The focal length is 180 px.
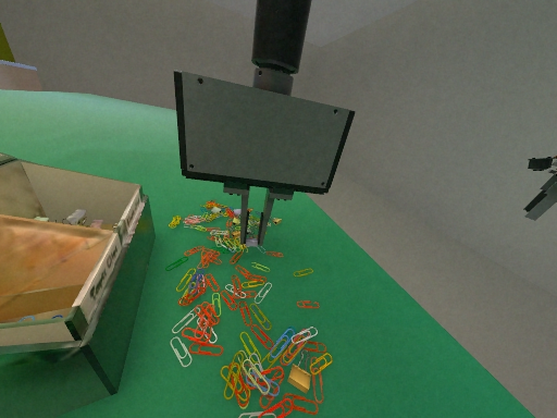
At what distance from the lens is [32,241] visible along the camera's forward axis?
124 mm

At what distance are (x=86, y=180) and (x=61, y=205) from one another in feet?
0.132

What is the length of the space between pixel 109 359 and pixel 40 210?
7.34 inches

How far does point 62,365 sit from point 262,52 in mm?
229

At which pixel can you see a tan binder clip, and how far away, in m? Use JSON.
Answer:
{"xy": [295, 379], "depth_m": 0.142}

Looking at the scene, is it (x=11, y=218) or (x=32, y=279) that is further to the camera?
(x=32, y=279)

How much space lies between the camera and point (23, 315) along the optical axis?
145 mm

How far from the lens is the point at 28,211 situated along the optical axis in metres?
0.173

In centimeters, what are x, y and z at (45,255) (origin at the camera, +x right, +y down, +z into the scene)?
(-17.4, 3.4, 13.2)

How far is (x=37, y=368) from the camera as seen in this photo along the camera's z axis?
86mm

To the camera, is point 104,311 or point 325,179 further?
point 325,179

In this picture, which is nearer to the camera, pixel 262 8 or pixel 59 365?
pixel 59 365

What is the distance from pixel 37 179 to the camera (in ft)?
0.578

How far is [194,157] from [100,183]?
0.420 feet

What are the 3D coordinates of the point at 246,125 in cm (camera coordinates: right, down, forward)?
(-2.8, -7.3, 15.5)

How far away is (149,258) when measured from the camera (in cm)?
22.2

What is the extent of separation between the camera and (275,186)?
0.611ft

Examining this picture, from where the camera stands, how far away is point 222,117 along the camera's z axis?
150 millimetres
